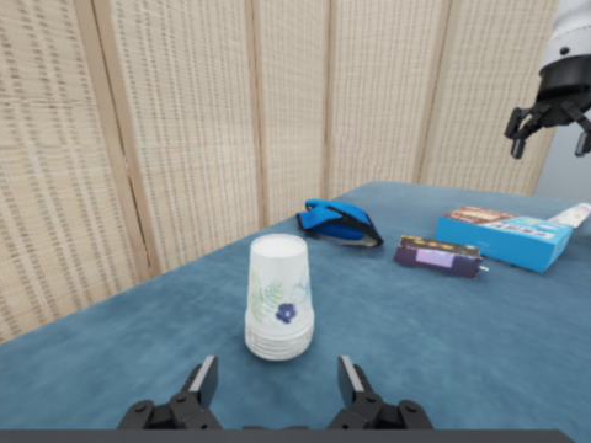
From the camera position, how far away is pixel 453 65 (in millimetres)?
1150

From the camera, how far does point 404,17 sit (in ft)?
3.65

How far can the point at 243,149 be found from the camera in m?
0.89

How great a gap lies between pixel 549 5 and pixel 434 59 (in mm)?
457

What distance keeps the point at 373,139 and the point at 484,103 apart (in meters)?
0.50

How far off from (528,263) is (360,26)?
48.31 inches

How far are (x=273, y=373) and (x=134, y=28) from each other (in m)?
0.76

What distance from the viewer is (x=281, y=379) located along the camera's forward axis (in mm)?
214

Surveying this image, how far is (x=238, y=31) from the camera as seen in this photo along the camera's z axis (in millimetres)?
784

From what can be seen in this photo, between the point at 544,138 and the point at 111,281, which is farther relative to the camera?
the point at 544,138

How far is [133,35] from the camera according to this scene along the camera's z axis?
550 mm

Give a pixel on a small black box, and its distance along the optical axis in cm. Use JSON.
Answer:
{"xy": [454, 260], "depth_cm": 37.9}

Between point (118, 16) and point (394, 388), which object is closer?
point (394, 388)

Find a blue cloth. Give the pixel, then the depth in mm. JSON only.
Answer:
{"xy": [351, 233], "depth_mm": 472}

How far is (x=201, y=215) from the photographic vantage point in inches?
31.10

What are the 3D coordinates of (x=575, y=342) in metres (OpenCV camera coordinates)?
(0.284, 0.124, 0.268)

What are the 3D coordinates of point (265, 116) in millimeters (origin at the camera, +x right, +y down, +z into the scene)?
(-125, -408, 952)

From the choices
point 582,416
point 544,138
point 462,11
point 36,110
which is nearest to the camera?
point 582,416

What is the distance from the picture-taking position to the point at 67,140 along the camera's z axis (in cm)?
48.1
